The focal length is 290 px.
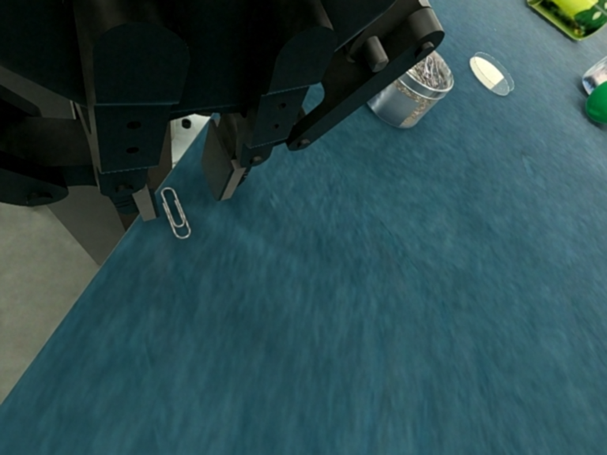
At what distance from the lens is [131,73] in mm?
39

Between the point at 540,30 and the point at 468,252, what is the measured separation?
0.573 metres

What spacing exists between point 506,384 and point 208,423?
0.570ft

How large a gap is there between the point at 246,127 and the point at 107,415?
0.113 metres

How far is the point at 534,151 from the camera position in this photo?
0.315m

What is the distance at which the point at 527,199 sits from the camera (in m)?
0.269

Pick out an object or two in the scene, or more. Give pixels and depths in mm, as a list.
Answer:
- clear round disc (485, 65): 357 mm
- loose silver paperclip (176, 203): 143 mm

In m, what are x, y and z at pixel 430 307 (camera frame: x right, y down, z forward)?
(0.078, 0.050, 0.177)

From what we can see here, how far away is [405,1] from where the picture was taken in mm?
70

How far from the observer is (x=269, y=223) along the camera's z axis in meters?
0.159

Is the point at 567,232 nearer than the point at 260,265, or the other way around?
the point at 260,265

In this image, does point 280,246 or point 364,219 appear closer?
point 280,246

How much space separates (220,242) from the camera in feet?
0.475

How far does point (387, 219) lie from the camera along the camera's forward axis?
193 millimetres

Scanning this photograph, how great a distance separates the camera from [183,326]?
4.87 inches

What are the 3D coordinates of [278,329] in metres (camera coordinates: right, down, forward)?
(-0.012, 0.049, 0.138)

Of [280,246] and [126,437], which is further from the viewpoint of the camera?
[280,246]

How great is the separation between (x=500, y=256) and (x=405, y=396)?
0.461 ft
